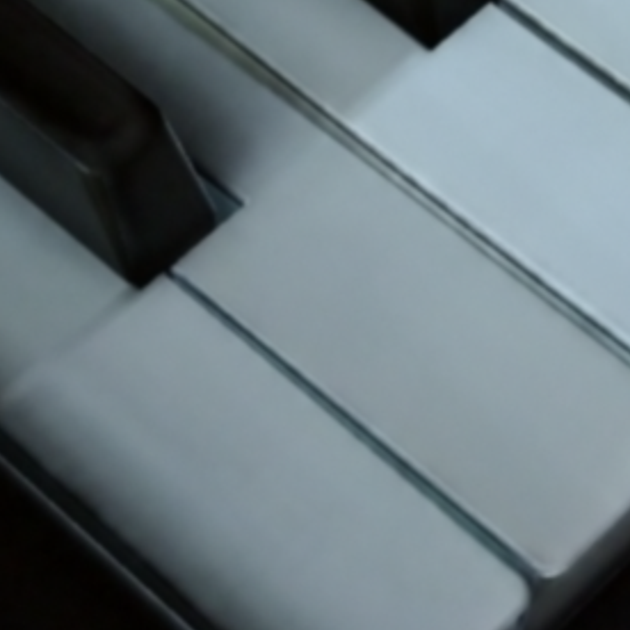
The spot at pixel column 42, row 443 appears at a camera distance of 21.9 centimeters.
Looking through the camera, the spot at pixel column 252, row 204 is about 23.3 centimeters away.
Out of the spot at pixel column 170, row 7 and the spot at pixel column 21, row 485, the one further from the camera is the spot at pixel column 170, row 7.
